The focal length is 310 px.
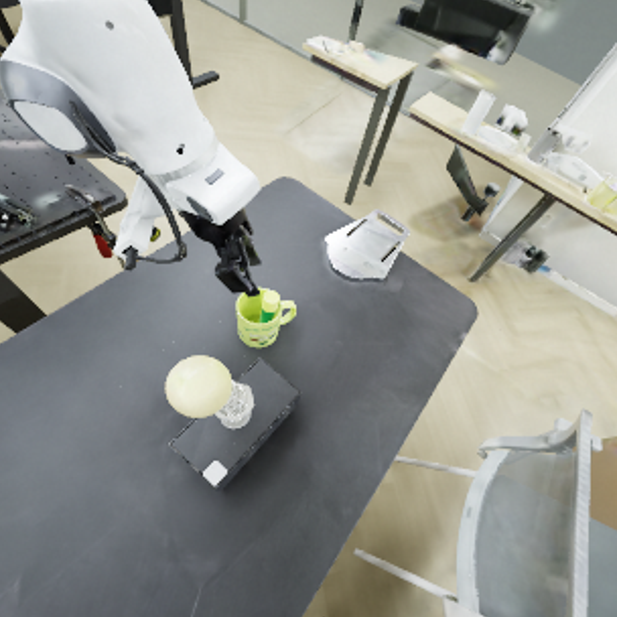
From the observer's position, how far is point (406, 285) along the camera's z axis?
0.827 m

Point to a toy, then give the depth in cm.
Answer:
(195, 392), 33.9 cm

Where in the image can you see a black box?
[220, 445]

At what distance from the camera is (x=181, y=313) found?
67.8 centimetres

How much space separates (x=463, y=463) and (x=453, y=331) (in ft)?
2.912

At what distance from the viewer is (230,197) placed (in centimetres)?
33.6

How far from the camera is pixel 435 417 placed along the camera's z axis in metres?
1.396

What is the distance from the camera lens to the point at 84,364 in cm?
58.8

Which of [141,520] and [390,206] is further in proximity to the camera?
[390,206]

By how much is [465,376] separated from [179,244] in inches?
62.90

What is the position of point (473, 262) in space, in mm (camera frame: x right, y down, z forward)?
(1091, -264, 2043)

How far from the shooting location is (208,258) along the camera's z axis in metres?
0.772

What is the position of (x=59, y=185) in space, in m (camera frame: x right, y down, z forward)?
(-0.563, -0.266, 0.785)

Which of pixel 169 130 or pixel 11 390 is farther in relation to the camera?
pixel 11 390

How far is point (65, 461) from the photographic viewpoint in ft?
1.620

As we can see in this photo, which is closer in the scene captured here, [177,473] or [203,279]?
[177,473]

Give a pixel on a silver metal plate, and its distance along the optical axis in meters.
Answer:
(360,250), 0.845 meters

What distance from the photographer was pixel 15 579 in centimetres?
40.6

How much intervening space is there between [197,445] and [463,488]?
1266mm

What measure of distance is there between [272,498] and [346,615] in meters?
0.864
